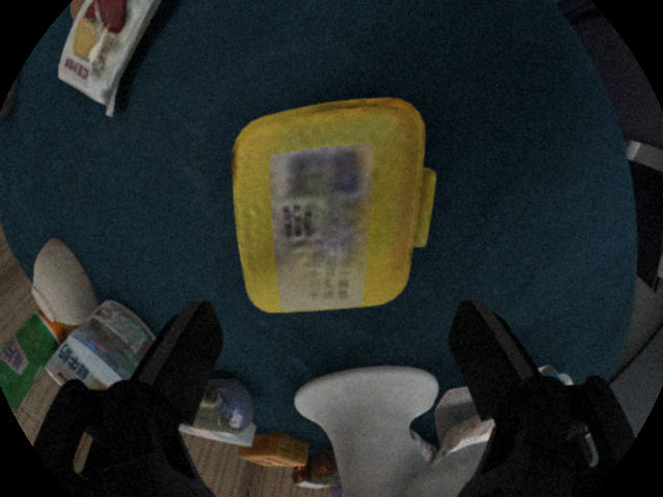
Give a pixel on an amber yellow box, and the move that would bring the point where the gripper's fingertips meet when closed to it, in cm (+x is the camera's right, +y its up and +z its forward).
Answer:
(274, 442), offset (-8.6, -26.0, 19.1)

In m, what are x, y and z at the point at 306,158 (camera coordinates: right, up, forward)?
(-0.009, 0.031, 0.082)

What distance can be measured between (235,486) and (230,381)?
0.575 metres

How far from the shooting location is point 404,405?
0.190 meters

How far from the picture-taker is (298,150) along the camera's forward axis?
0.081 meters

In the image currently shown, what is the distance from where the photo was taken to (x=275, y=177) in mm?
86

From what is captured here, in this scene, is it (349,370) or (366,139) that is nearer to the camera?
(366,139)

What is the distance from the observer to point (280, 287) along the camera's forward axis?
0.108m

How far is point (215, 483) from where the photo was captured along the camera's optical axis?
0.391 metres

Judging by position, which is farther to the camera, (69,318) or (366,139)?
(69,318)

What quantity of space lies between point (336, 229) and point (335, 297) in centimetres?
3.3

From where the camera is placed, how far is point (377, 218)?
0.300ft

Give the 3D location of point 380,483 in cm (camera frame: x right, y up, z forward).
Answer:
(3.4, -16.4, 11.5)

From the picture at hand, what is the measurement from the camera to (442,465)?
10.8 cm

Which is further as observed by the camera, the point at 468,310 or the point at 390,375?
the point at 390,375

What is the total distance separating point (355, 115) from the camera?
2.93 inches

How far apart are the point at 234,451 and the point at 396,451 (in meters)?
0.650

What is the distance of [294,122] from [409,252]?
0.069 meters

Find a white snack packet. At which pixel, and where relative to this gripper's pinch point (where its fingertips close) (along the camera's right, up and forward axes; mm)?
(111, 75), offset (-140, 132, -3)
